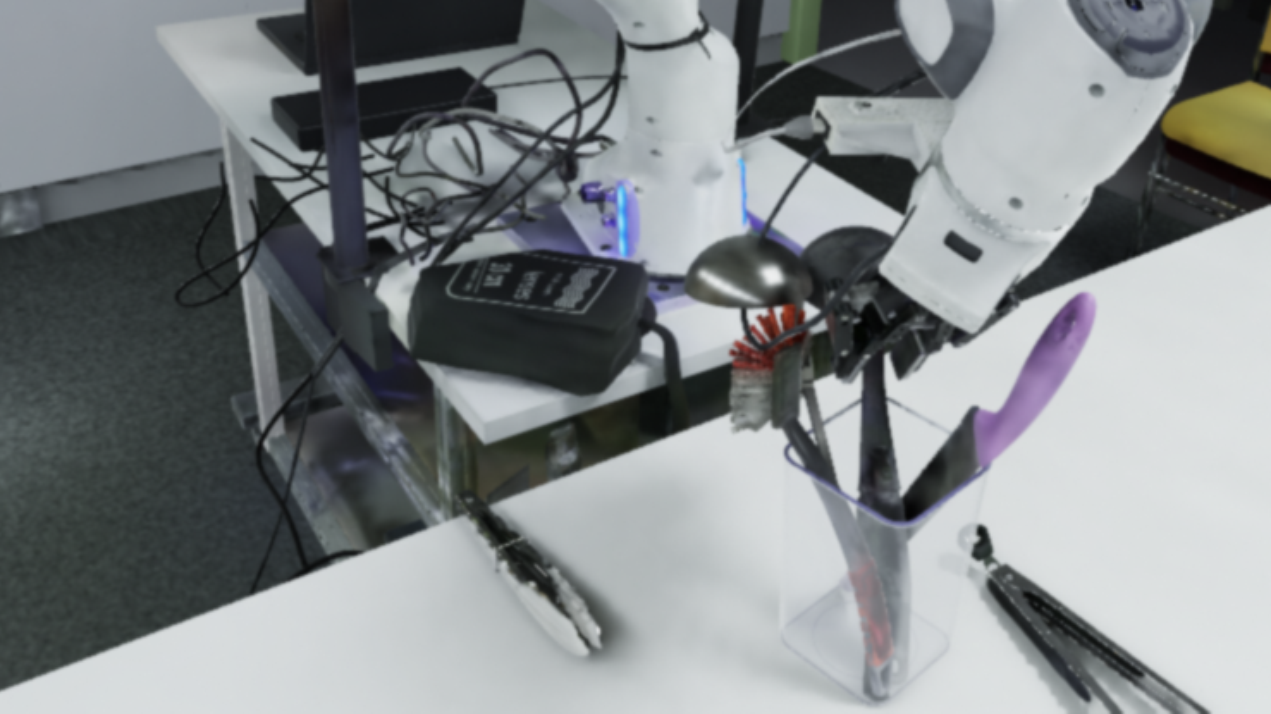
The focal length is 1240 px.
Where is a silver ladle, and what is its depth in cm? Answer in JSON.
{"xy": [736, 274], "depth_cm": 82.5}
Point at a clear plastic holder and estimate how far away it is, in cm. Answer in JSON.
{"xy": [847, 601], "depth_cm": 81.2}
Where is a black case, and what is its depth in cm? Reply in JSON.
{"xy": [466, 312], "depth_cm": 112.0}
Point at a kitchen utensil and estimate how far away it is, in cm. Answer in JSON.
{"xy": [759, 393], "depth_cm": 81.0}
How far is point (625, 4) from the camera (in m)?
1.139
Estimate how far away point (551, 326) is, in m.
1.099
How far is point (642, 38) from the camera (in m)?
1.174
